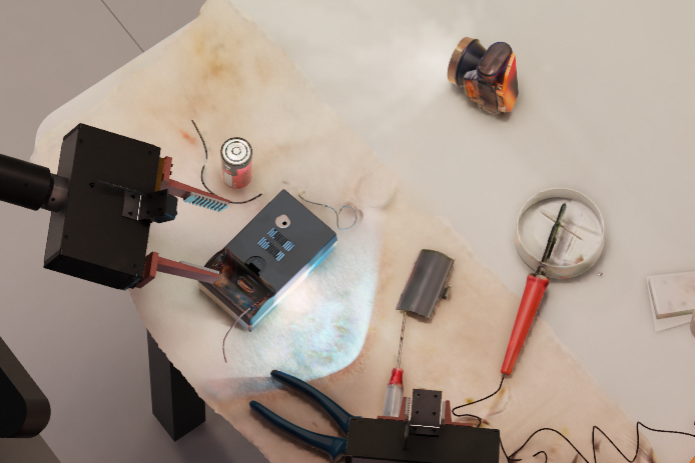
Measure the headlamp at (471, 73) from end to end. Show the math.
Physical size: about 7.0 cm
Edges: (447, 70), (517, 80)
Apparent size = sqrt((517 - 447)^2 + (80 - 70)^2) = 71 px
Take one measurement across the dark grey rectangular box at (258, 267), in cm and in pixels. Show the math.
Physical size: about 13.1 cm
Edges: (220, 305), (313, 213)
Apparent size = sqrt((313 - 220)^2 + (305 - 213)^2) = 131 px
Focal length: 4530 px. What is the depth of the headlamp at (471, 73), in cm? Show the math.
Distance = focal length * physical size / apparent size = 4530 * 7.0 / 71 = 446.6 cm
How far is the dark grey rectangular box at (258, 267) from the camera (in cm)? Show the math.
Distance = focal length * physical size / apparent size = 4530 * 13.1 / 131 = 453.0 cm
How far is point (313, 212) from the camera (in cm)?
452.6
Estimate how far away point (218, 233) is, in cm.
452.1
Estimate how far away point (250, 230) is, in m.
4.48
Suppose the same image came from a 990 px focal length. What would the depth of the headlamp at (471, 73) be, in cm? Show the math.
Distance = focal length * physical size / apparent size = 990 * 7.0 / 71 = 97.6 cm
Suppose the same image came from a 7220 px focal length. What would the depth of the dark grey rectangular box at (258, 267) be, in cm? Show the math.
Distance = focal length * physical size / apparent size = 7220 * 13.1 / 131 = 722.0 cm
